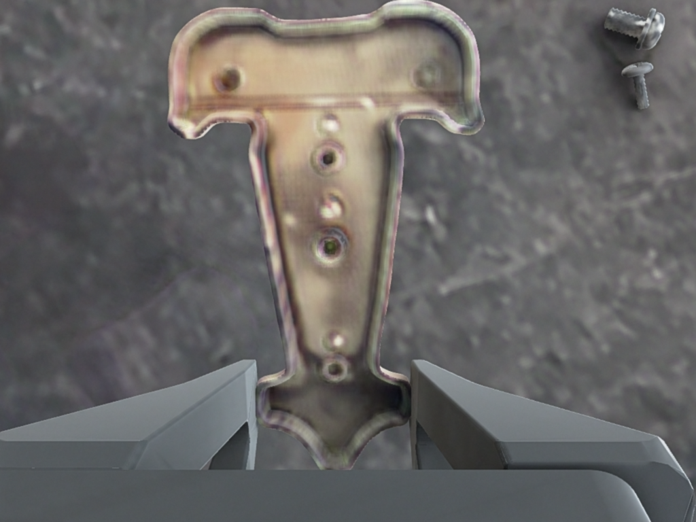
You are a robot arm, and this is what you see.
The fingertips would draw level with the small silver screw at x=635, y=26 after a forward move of 79 millimeters.
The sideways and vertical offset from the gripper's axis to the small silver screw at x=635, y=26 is 80 millimeters right and 65 millimeters up.
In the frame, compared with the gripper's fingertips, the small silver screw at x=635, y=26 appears higher.
